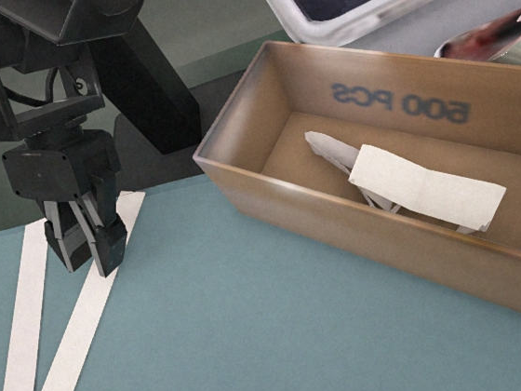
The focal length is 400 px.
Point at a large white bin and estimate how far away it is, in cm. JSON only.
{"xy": [484, 36], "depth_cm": 64.2}
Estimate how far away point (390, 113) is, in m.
0.377
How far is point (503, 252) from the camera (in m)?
0.214
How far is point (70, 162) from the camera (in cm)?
32.0
